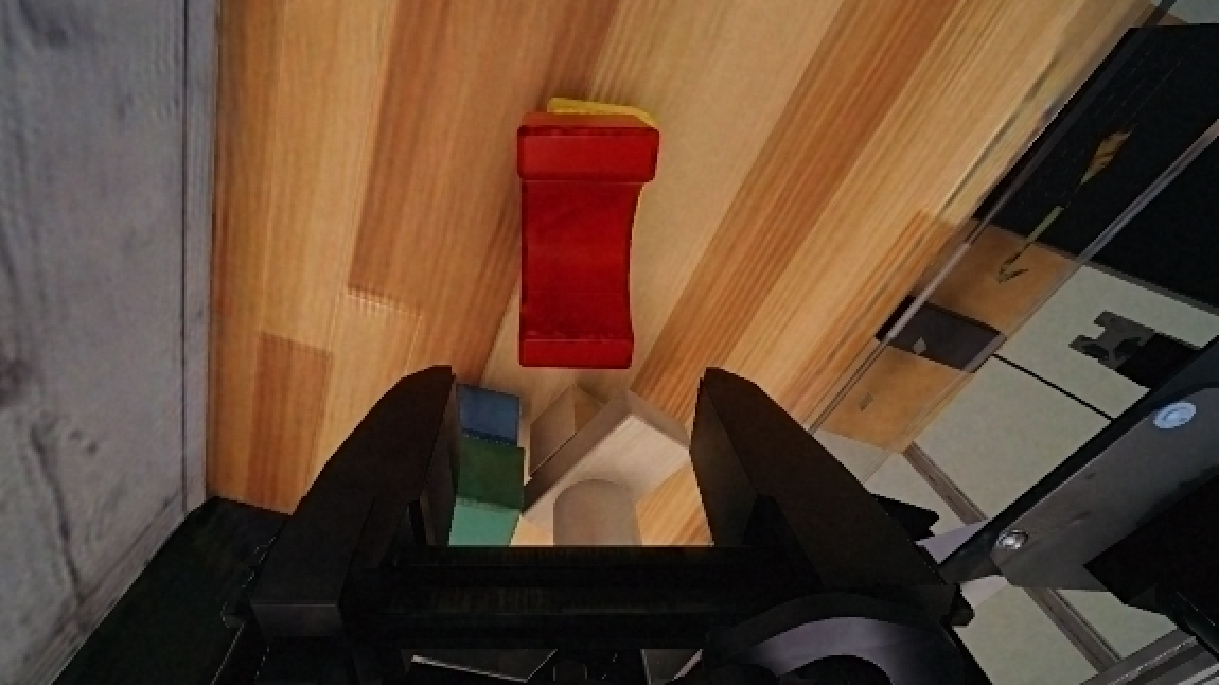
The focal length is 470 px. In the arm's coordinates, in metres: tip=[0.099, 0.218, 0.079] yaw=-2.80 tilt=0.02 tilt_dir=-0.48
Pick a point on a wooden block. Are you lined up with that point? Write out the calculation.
Wooden block: at (569, 423)
Where the gripper would land: (572, 358)
Gap right in the image ≈ 0.001 m
Gap up in the image ≈ -0.053 m
Image right, in the arm's axes = (cos(yaw), sin(yaw)) = (cos(-2.80), sin(-2.80)) = (-0.942, -0.335)
Image up, in the arm's axes = (-sin(yaw), cos(yaw)) = (0.335, -0.942)
Move = gap right × image right + gap up × image up = 0.001 × (-0.942, -0.335) + (-0.053) × (0.335, -0.942) = (-0.019, 0.050) m
Target = tip + move = (0.099, 0.218) + (-0.019, 0.050) = (0.080, 0.268) m
Length of the move = √((-0.019)² + 0.050²) = 0.053 m
Lined up (within 0.02 m)? 0.053 ≥ 0.02, so no
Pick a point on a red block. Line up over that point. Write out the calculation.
Red block: at (577, 266)
Where the gripper would land: (572, 358)
Gap right in the image ≈ 0.001 m
Gap up in the image ≈ 0.019 m
Image right, in the arm's axes = (cos(yaw), sin(yaw)) = (cos(-2.80), sin(-2.80)) = (-0.942, -0.335)
Image up, in the arm's axes = (-sin(yaw), cos(yaw)) = (0.335, -0.942)
Move = gap right × image right + gap up × image up = 0.001 × (-0.942, -0.335) + 0.019 × (0.335, -0.942) = (0.005, -0.018) m
Target = tip + move = (0.099, 0.218) + (0.005, -0.018) = (0.104, 0.200) m
Length of the move = √(0.005² + (-0.018)²) = 0.019 m
Lined up before the move (within 0.02 m)? 0.019 < 0.02, so yes
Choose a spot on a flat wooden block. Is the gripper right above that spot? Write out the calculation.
Flat wooden block: at (628, 448)
Where the gripper would land: (572, 358)
Gap right in the image ≈ 0.020 m
Gap up in the image ≈ -0.043 m
Image right, in the arm's axes = (cos(yaw), sin(yaw)) = (cos(-2.80), sin(-2.80)) = (-0.942, -0.335)
Image up, in the arm's axes = (-sin(yaw), cos(yaw)) = (0.335, -0.942)
Move = gap right × image right + gap up × image up = 0.020 × (-0.942, -0.335) + (-0.043) × (0.335, -0.942) = (-0.033, 0.034) m
Target = tip + move = (0.099, 0.218) + (-0.033, 0.034) = (0.066, 0.252) m
Length of the move = √((-0.033)² + 0.034²) = 0.047 m
Lined up (within 0.02 m)? 0.047 ≥ 0.02, so no
